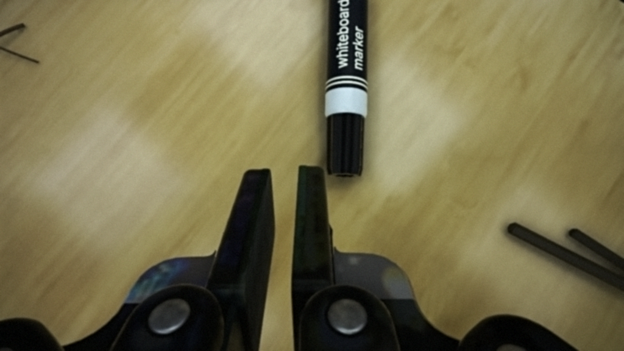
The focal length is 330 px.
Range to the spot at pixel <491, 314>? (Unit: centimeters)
14.7 cm
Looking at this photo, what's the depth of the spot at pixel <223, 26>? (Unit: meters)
0.161 m
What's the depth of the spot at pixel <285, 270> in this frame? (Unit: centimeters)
14.6 cm
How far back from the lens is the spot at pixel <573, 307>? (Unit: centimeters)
14.8 cm
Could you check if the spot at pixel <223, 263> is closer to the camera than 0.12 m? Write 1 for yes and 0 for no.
1
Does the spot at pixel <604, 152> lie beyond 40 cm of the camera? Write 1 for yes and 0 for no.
0
